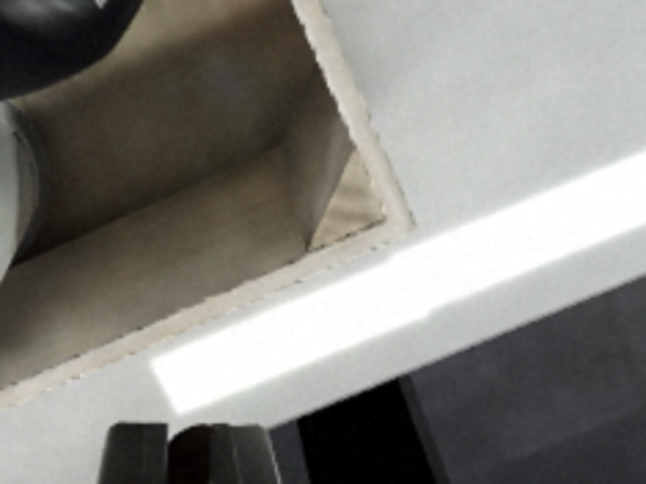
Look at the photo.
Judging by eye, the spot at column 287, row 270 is 23cm from the camera.
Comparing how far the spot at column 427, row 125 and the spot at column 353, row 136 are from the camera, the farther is the spot at column 427, row 125.
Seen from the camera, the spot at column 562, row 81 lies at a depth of 29cm.
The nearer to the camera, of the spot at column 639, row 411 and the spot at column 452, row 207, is the spot at column 452, row 207.
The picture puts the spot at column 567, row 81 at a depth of 29cm.
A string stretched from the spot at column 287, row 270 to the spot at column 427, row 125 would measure 7cm.
